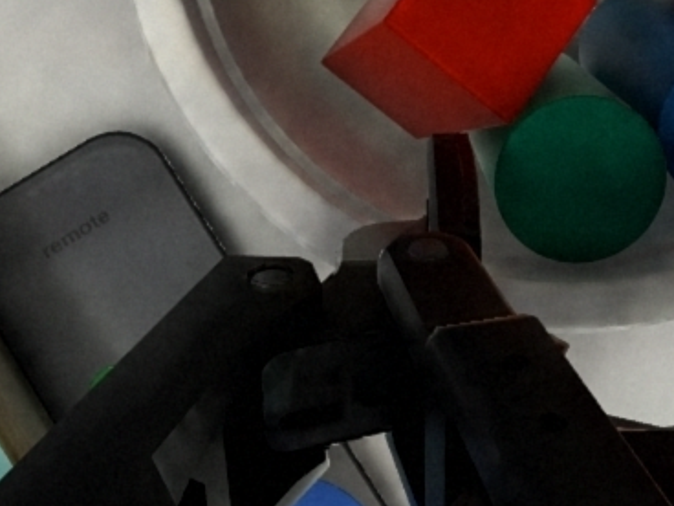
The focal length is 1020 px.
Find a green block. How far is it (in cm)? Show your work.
Position in the image: (576, 158)
Edge pixels: (522, 108), (633, 243)
Span in pixels = sqrt((633 - 522)^2 + (243 - 108)^2) = 175 px
True span ≈ 3.1 cm
Distance from the camera = focal length * true span / span in pixels = 1020 * 3.1 / 175 = 18.1 cm
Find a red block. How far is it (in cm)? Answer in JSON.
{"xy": [486, 39], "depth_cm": 17.5}
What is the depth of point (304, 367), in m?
0.114
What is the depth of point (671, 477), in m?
0.090
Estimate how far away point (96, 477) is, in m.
0.085
